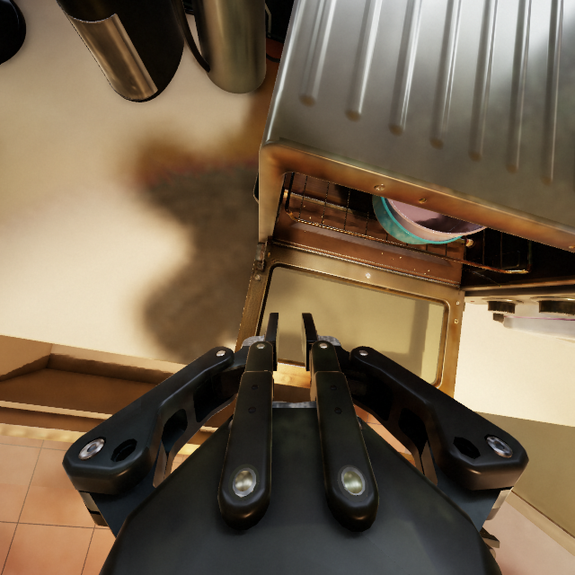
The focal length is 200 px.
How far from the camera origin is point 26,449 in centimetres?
105.1

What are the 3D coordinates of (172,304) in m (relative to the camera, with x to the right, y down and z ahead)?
(-0.194, 0.028, 0.339)

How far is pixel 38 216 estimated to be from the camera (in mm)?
322

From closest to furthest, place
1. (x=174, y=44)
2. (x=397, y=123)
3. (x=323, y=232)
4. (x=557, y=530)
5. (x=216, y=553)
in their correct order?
(x=216, y=553)
(x=397, y=123)
(x=323, y=232)
(x=174, y=44)
(x=557, y=530)

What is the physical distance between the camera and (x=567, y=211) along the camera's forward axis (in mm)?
139

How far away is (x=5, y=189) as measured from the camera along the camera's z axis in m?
0.319

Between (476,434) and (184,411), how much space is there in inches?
3.91

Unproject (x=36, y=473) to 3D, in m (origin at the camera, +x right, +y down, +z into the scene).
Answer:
(-1.304, 0.964, 1.049)

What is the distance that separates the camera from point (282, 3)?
354 millimetres

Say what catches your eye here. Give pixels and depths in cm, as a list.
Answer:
- blue bowl (386, 224): 21.7 cm
- oven wire rack (303, 221): 22.3 cm
- metallic container (227, 49): 31.9 cm

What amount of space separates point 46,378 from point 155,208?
474mm

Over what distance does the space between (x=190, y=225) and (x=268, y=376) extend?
0.351 metres

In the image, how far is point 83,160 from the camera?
0.338 metres

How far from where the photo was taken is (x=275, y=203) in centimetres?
17.8

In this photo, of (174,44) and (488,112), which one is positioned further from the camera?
(174,44)

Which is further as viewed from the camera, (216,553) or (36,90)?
(36,90)

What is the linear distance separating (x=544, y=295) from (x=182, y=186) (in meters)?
0.542

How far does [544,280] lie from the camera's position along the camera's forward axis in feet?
0.770
